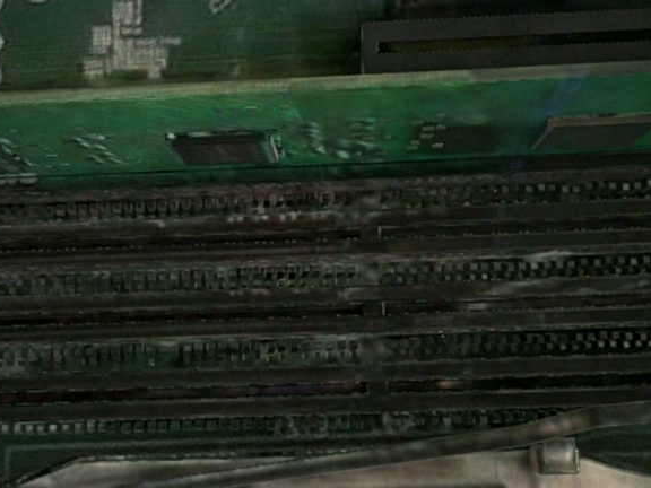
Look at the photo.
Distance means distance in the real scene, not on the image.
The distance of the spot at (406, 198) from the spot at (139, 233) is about 38 mm.
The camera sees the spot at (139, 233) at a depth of 104 mm.
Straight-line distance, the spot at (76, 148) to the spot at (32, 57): 31 mm.
